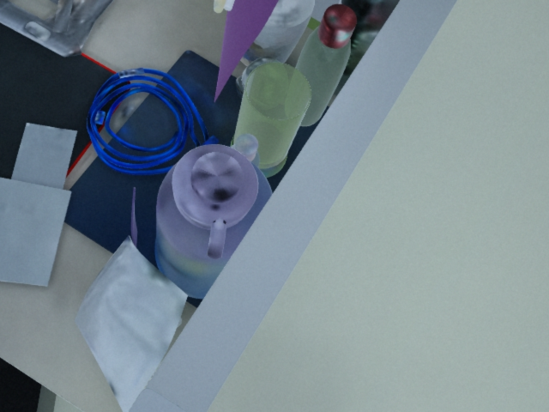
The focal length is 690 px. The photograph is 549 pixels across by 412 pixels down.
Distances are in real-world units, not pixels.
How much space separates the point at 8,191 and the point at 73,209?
79mm

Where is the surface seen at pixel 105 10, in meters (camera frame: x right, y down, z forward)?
(-0.233, -0.268, 0.951)

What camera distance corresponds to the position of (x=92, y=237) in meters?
0.833

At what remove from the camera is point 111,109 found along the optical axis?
0.891 meters

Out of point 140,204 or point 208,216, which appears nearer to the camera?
point 208,216

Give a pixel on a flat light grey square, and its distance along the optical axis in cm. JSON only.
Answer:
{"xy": [33, 193], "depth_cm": 83.6}

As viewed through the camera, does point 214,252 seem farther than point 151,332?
No

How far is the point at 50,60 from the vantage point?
0.910 meters

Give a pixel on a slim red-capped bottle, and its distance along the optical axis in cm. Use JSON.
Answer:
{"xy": [337, 27], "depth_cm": 75.1}

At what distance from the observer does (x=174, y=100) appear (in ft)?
2.983

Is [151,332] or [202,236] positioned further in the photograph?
[151,332]

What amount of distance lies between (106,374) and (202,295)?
0.145 metres

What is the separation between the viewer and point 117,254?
75.6 cm

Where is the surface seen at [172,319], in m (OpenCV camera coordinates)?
(-0.105, 0.117, 0.714)

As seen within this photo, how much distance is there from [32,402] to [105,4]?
70.7 centimetres

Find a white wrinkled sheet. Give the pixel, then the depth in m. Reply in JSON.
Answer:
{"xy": [143, 306], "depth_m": 0.713}

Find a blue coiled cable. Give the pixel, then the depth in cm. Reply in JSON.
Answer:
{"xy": [128, 75], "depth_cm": 90.1}

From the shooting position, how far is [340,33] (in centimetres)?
75.1

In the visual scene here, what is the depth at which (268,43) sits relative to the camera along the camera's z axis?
87.9 cm

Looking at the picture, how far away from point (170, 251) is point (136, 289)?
0.177ft

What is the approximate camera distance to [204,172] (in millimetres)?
638
